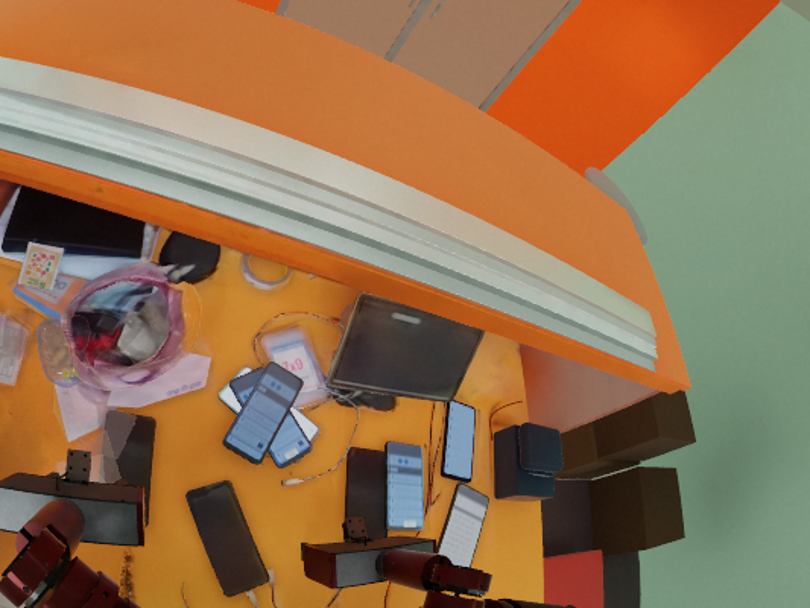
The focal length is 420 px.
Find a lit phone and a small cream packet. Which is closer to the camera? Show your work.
Lit phone: at (266, 415), depth ≈ 64.0 cm
Small cream packet: at (32, 271), depth ≈ 54.3 cm
Compare the depths: 54.3 < 64.0
Closer: small cream packet
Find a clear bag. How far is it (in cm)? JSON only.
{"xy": [0, 348], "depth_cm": 48.7}
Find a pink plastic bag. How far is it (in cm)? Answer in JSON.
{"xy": [166, 315], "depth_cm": 59.7}
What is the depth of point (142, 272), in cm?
60.2
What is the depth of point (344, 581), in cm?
41.0
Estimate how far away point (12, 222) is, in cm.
54.4
